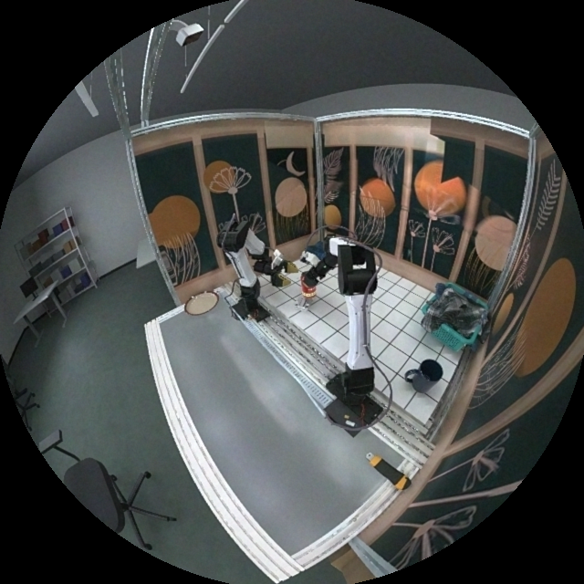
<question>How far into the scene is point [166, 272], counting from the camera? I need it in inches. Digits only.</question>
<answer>35.9</answer>
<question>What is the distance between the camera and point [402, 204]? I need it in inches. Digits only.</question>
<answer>35.7</answer>
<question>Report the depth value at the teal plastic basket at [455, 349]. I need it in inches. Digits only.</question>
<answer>24.6</answer>
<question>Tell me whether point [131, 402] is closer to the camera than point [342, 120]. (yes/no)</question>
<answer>no</answer>
